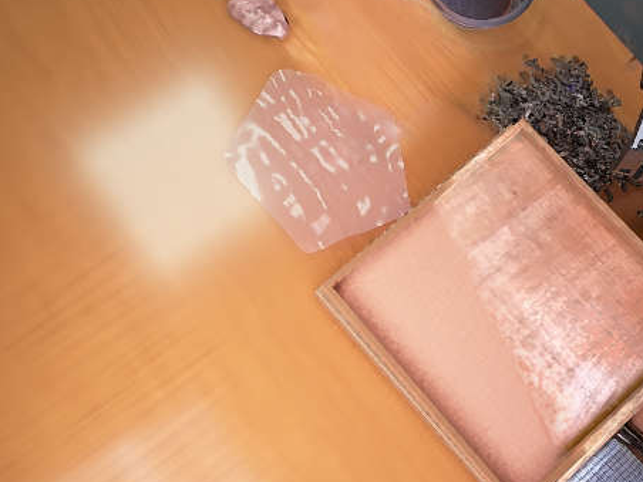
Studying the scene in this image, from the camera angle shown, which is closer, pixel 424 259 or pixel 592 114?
pixel 424 259

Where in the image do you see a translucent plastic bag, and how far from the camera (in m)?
(359, 182), 1.322 m

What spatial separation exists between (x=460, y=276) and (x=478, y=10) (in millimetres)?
464

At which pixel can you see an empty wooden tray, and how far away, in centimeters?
(541, 295), 123.2 centimeters

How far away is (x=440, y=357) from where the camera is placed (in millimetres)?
1207

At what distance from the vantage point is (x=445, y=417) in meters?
1.186

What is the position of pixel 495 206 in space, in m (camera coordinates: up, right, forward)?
(0.050, 0.254, 1.262)

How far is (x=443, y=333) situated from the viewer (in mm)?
1215

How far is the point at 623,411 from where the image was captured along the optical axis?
3.844ft

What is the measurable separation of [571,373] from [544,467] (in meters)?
0.134

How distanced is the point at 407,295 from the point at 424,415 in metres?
0.170

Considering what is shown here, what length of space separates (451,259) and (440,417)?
225 millimetres

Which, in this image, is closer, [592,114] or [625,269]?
[625,269]

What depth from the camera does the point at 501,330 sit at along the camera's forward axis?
1218 mm

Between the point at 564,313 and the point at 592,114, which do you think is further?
the point at 592,114

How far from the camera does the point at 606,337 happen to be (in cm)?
121.8

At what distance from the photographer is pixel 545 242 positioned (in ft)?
4.102

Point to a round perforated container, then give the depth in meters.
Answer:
(482, 6), 1.411 meters

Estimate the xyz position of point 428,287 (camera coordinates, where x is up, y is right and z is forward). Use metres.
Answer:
(-0.067, 0.153, 1.231)

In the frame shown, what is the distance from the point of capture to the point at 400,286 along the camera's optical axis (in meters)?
1.231
